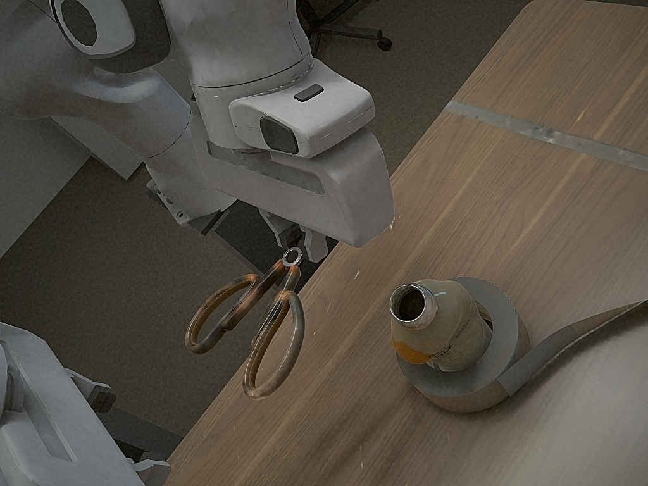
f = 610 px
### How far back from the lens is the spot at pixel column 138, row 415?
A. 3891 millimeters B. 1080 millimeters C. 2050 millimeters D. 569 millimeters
C

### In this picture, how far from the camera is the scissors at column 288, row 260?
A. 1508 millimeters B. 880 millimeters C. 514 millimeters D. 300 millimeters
C

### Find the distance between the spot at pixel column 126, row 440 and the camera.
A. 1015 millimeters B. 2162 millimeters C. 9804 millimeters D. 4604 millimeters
A

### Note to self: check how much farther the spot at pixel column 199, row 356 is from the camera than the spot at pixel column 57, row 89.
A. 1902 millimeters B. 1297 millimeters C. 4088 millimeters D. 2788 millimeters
B

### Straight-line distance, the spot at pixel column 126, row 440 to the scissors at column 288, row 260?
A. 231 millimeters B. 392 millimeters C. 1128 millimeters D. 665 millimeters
D

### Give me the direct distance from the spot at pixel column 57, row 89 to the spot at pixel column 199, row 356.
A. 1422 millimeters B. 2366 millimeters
A

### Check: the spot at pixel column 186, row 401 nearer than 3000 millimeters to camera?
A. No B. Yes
B

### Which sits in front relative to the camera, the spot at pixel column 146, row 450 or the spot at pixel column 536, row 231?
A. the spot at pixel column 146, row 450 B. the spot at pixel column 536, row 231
B

